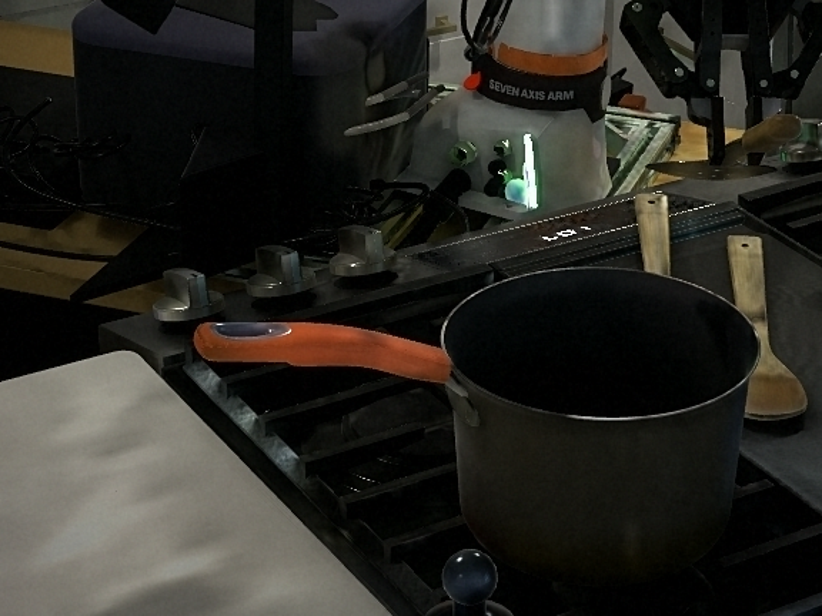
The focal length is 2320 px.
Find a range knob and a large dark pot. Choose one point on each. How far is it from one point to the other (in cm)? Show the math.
Range knob: pixel (368, 248), depth ≈ 178.9 cm
Large dark pot: pixel (594, 385), depth ≈ 151.1 cm
Gap across the image ≈ 19.4 cm
Depth gap = 178.9 − 151.1 = 27.8 cm
Distance = √(gap across the image² + depth gap²) = √(19.4² + 27.8²) = 33.9 cm
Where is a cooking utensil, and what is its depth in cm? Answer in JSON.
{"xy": [781, 127], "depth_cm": 121.3}
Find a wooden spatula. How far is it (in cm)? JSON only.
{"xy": [651, 230], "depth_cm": 182.0}
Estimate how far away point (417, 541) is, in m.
1.437
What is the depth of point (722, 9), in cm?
139.0
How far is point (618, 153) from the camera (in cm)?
249.9
